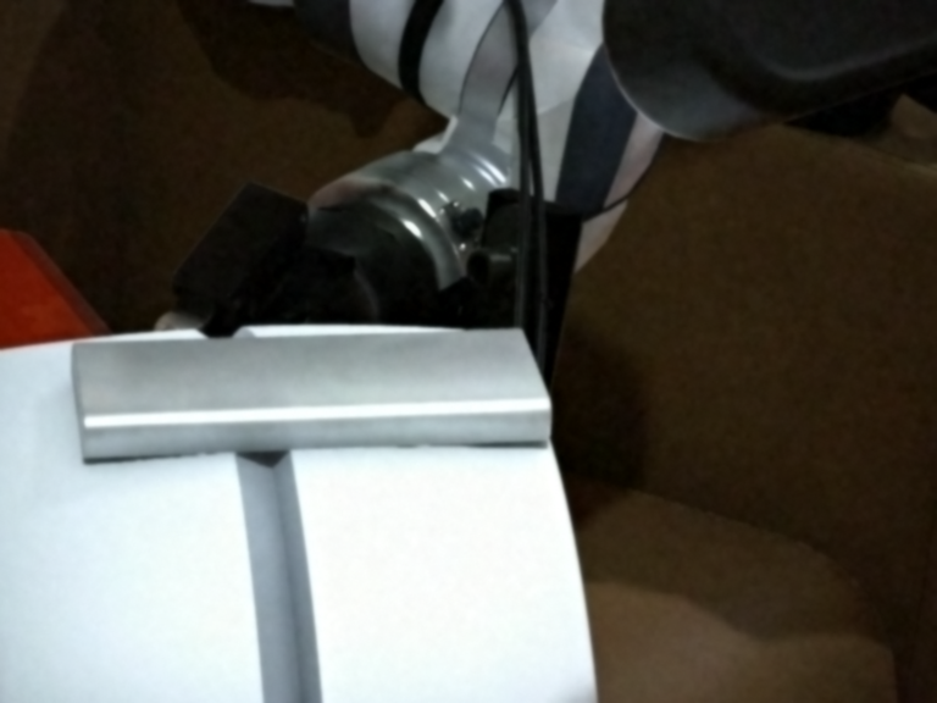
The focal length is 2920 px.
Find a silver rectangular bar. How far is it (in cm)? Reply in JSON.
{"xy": [149, 389], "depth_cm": 55.1}
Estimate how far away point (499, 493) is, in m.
0.551
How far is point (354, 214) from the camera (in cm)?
120.7
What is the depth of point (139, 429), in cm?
54.3
